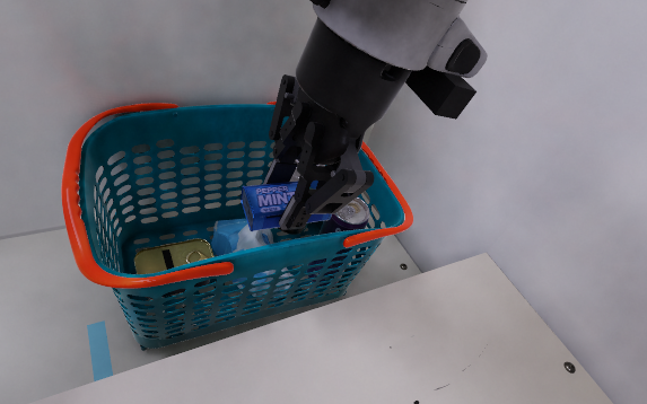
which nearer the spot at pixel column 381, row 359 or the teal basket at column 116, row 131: spot at pixel column 381, row 359
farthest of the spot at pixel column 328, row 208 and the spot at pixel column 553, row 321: spot at pixel column 553, row 321
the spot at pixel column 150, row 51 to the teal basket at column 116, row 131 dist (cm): 10.9
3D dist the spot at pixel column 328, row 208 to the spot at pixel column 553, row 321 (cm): 36.5
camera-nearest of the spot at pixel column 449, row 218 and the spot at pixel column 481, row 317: spot at pixel column 481, row 317
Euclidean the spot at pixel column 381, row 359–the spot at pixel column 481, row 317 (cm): 15.1
